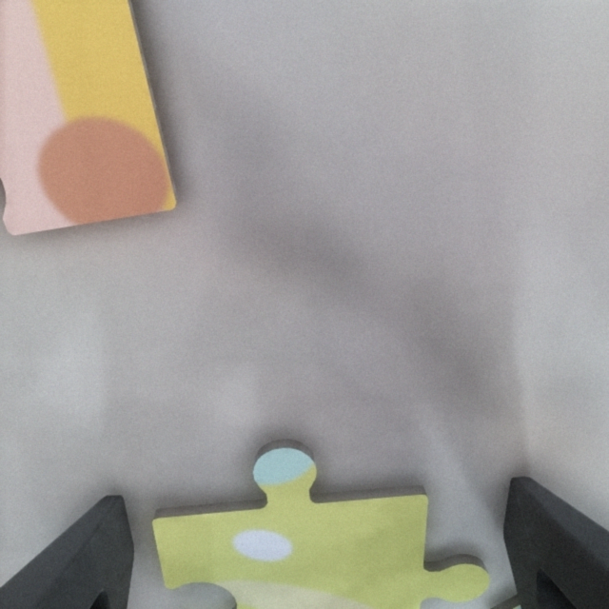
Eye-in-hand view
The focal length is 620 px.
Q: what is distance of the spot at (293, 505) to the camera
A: Roughly 10.4 cm from the viewpoint.
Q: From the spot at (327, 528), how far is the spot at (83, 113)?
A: Around 7.5 cm, point to point.
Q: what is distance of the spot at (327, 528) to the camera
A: Depth: 10.7 cm.
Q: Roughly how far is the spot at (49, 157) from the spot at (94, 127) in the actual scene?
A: It's about 0.7 cm.
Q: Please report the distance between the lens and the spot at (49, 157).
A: Close to 7.6 cm.
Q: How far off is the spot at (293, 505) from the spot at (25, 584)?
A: That's roughly 4.2 cm.
